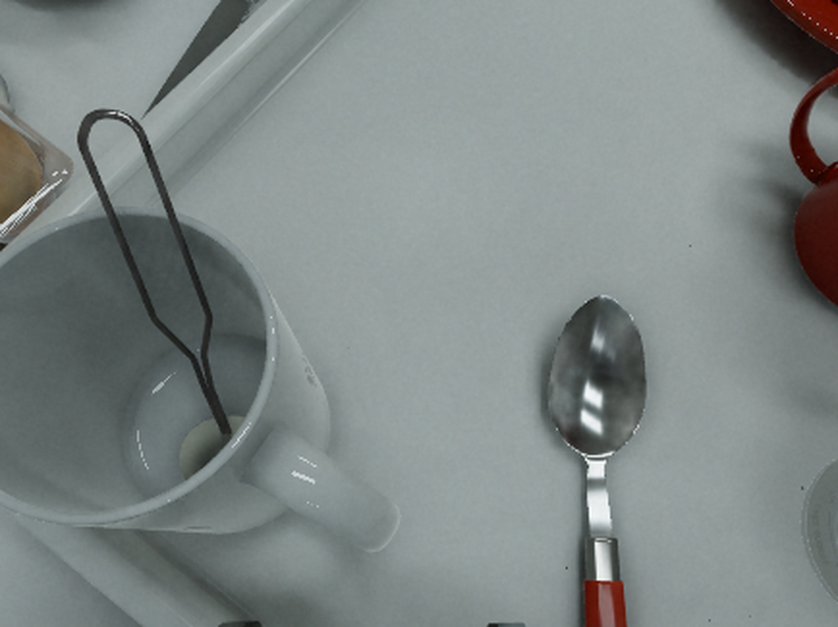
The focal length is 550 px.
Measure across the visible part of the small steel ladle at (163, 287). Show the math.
Actual span ≈ 1.8 cm
Edges: (140, 295), (198, 276)
Span in the image = √((198 − 140)² + (295 − 276)²) = 61 px
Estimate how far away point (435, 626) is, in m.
0.206
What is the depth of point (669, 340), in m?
0.240
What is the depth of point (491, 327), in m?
0.239
